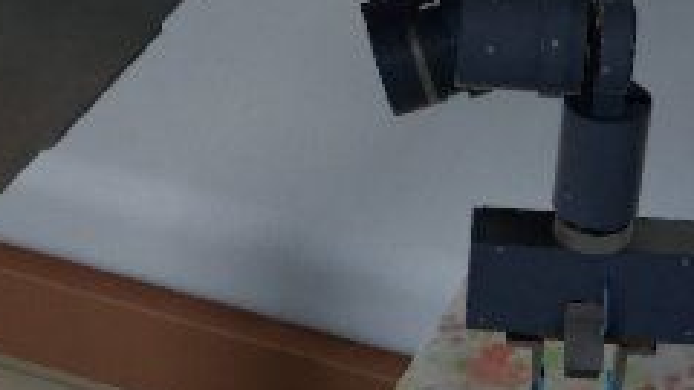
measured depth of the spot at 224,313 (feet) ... 8
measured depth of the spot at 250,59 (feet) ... 9
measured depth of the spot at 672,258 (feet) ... 5
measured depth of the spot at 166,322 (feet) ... 8
